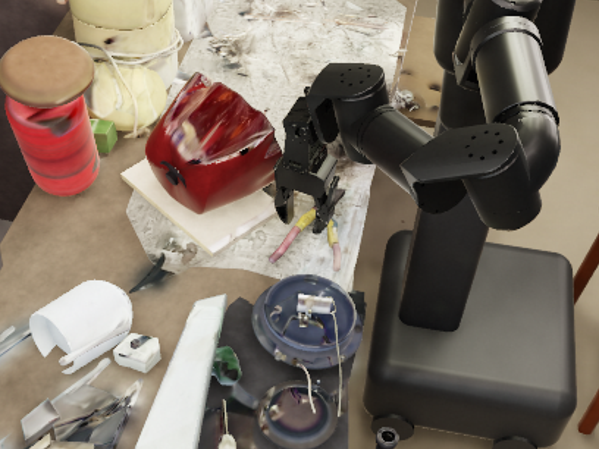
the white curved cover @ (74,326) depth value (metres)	1.26
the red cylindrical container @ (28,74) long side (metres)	0.28
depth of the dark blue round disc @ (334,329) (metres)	1.33
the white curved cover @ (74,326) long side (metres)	0.16
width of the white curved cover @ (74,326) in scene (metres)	0.10
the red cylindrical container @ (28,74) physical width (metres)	0.12
